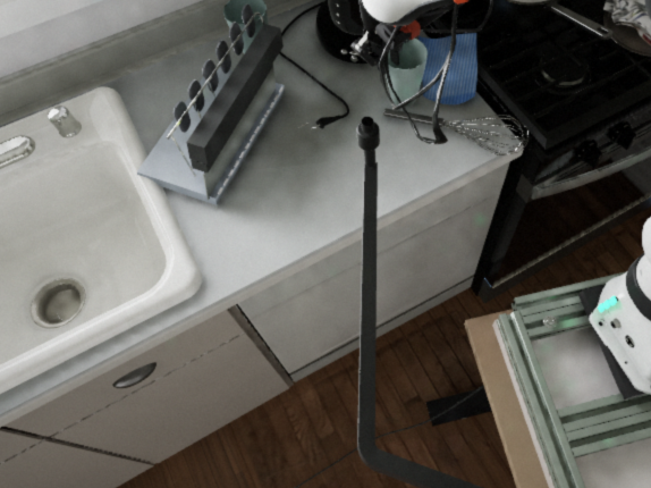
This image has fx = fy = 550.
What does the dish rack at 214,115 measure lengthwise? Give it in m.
0.374
